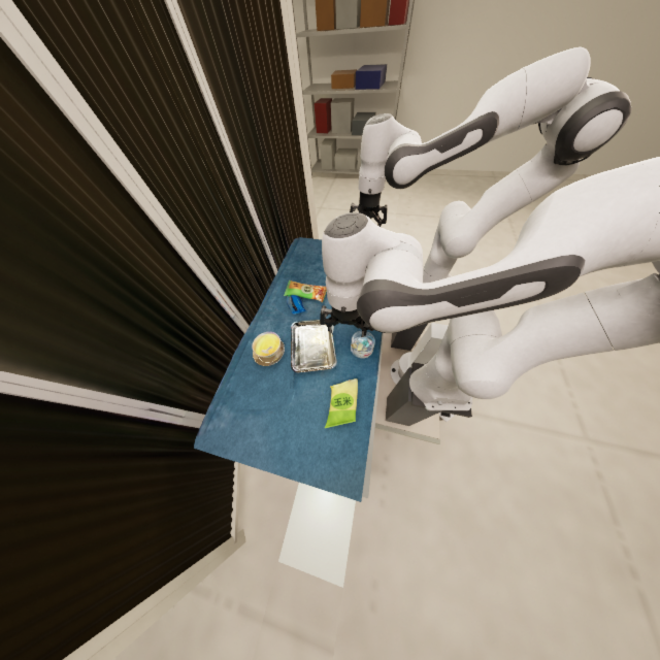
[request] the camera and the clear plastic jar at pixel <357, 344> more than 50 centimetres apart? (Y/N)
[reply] Y
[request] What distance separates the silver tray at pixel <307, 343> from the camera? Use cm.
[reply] 93.4 centimetres
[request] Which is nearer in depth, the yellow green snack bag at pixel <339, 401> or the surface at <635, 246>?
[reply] the surface at <635, 246>
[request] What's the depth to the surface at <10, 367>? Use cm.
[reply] 42.2 centimetres
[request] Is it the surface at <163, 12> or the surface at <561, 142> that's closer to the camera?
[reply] the surface at <561, 142>
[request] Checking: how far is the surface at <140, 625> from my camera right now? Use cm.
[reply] 54.7 centimetres
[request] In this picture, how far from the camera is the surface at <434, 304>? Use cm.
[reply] 27.2 centimetres
